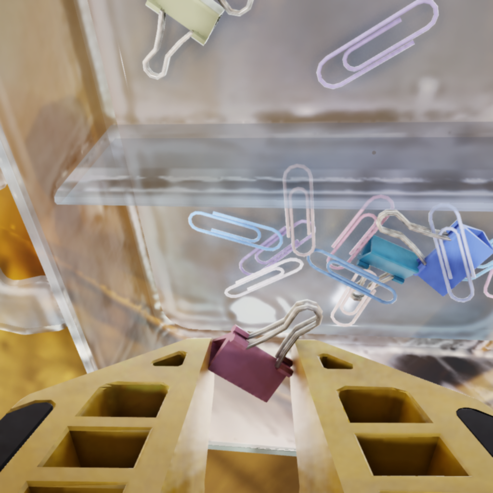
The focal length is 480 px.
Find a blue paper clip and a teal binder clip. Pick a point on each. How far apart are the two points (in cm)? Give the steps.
Blue paper clip: at (281, 236), depth ~ 13.8 cm
Teal binder clip: at (377, 253), depth ~ 13.3 cm
Gap in the image plane ~ 2.7 cm
Depth gap = 13.8 - 13.3 = 0.5 cm
Total distance = sqrt(gap in the image plane**2 + depth gap**2) = sqrt(2.7**2 + 0.5**2) = 2.7 cm
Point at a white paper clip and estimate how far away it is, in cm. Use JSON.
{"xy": [260, 272], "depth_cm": 14.6}
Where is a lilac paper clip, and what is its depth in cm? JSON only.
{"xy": [453, 229], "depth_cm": 12.6}
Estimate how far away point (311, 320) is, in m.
0.089
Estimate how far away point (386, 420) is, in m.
0.078
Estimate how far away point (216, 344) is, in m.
0.097
